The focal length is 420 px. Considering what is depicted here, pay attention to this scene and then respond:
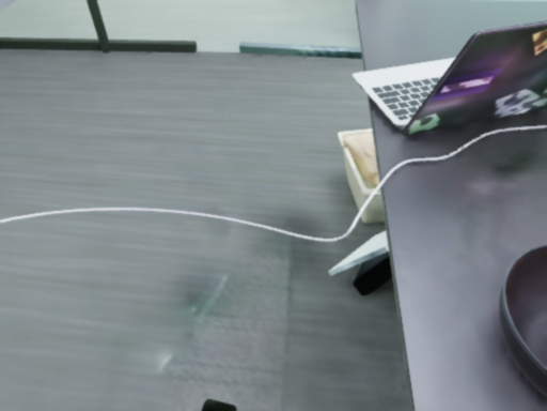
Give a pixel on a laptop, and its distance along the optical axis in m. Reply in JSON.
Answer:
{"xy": [439, 91], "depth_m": 0.537}

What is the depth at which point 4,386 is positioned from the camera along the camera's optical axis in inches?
43.78

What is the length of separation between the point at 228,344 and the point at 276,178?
2.403 ft

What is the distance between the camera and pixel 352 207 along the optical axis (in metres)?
1.577

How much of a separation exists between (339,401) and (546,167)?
76.6cm

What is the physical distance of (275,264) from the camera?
4.553 feet

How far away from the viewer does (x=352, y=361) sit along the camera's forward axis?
3.767ft

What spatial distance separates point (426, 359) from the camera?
1.291ft

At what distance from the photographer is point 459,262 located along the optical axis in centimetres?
47.3

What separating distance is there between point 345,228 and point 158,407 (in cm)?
82.2

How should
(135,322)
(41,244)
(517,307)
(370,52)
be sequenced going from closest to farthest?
(517,307) < (370,52) < (135,322) < (41,244)

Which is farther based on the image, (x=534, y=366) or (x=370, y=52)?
(x=370, y=52)

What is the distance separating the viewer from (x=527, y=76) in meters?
0.562

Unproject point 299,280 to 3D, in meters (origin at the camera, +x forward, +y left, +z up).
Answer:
(1.340, -0.084, -0.241)

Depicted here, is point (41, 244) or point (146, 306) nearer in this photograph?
point (146, 306)

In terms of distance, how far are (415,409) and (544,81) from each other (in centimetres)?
49.3

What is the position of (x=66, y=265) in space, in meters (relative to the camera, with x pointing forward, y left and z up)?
(1.398, 0.690, -0.201)

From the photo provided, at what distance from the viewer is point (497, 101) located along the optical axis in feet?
2.002

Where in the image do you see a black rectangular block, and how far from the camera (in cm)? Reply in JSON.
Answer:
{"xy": [374, 275], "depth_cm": 121.6}
